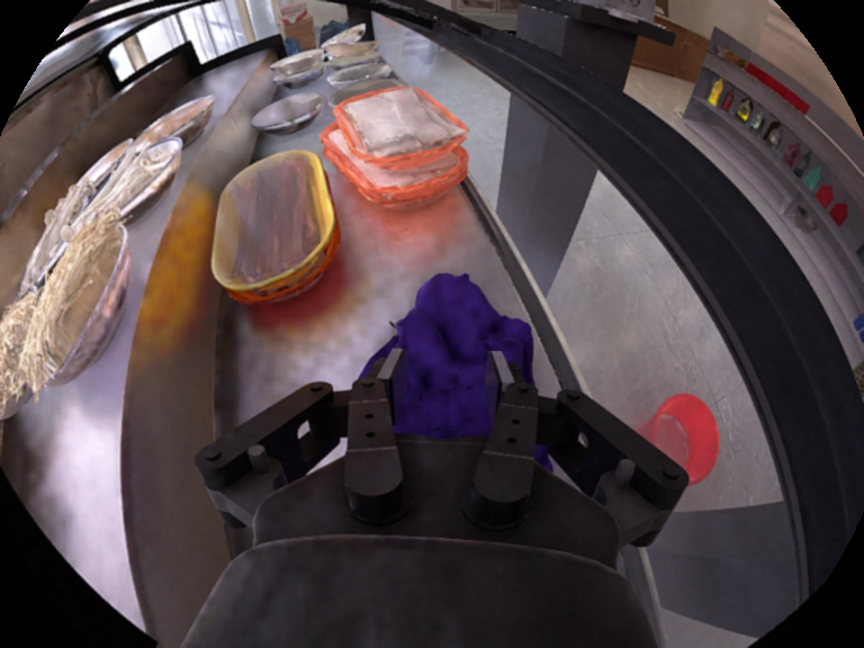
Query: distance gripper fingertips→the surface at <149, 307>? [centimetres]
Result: 21.4 centimetres
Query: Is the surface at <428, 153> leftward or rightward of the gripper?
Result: Left
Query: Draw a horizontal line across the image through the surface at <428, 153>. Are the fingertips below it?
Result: Yes
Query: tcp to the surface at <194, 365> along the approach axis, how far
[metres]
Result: 0.042 metres
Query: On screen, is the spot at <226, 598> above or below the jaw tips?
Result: Below
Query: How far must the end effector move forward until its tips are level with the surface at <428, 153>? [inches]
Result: 6.2 inches
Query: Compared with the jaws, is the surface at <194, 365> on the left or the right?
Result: Left
